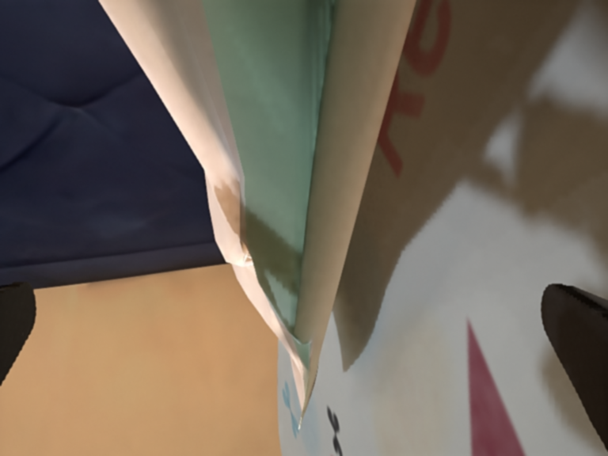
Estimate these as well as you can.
point-to-point distance the cream pillow at (262, 87)–the point at (526, 170):
17.3 cm
viewer distance to the point at (407, 213):
28.8 cm
the cream pillow at (262, 87) depth value:
4.3 cm
depth reading for the point at (526, 170):
19.7 cm
d(the point at (52, 2), the point at (187, 328)):
64.6 cm
farthest of the point at (509, 203) and the point at (596, 195):
the point at (509, 203)
est. distance the point at (596, 195) to the point at (407, 213):
12.4 cm
nearer of the point at (52, 2) and the point at (187, 328):
the point at (52, 2)
